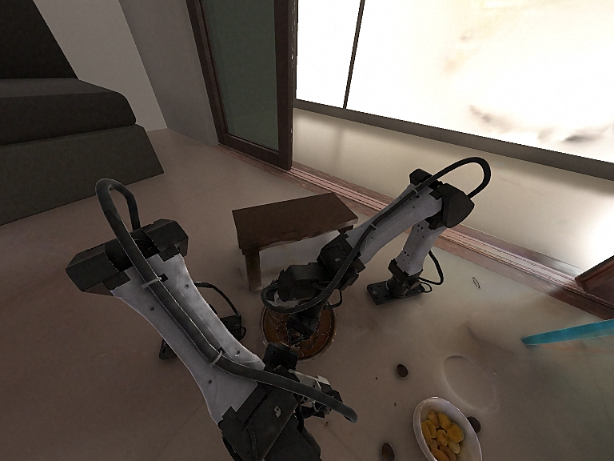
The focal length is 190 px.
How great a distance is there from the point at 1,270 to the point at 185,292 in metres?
1.02

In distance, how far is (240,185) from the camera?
1.17 meters

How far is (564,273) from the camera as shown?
31.79 inches

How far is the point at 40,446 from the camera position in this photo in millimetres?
377

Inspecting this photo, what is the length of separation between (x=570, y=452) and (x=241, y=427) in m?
0.74

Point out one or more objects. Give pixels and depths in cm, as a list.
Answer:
- blue chair (581,331): 48.7 cm
- wooden stool (285,216): 66.9 cm
- white bowl (468,441): 39.2 cm

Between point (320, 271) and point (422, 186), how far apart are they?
0.25 meters

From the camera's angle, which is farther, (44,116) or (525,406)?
(44,116)

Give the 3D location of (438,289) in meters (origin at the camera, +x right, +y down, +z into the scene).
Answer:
(0.487, 0.218, 0.708)

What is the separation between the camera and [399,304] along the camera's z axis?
2.141 feet

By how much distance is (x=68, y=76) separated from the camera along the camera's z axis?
112.9cm

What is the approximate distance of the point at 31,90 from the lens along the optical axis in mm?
813

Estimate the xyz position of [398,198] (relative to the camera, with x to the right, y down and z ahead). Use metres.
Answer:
(0.176, -0.061, 0.368)

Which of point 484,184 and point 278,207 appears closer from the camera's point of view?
point 484,184

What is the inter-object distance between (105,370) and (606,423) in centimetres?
121.8

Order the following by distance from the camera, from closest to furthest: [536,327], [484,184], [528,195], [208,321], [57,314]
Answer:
1. [208,321]
2. [484,184]
3. [57,314]
4. [536,327]
5. [528,195]

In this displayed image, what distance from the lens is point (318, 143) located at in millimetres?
1831

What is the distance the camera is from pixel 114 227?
6.97 inches
